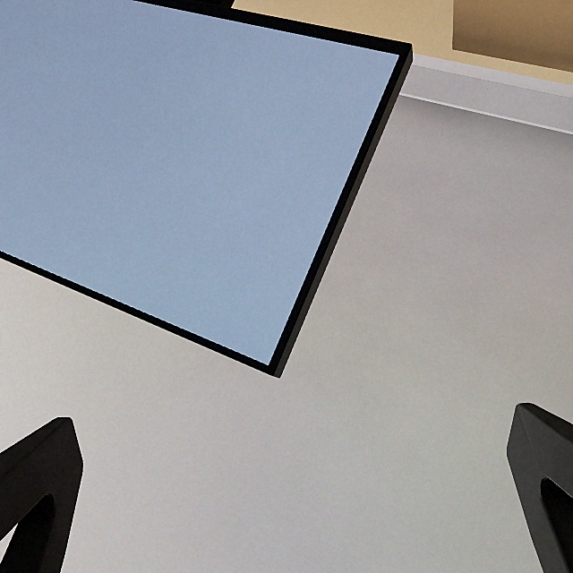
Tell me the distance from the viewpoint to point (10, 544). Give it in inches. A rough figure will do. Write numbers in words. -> Four inches
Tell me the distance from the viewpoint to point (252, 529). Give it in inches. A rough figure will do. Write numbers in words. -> Forty-six inches
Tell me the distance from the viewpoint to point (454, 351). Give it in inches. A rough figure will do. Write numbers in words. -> Forty-six inches
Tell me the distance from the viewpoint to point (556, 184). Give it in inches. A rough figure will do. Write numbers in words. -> Forty-seven inches
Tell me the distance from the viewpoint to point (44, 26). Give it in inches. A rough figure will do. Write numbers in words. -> Twenty-five inches
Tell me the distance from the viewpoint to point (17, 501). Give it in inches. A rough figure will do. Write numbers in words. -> Four inches
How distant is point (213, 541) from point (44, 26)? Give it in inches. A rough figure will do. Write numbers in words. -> Forty inches
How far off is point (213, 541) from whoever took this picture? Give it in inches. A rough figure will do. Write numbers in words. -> Forty-seven inches
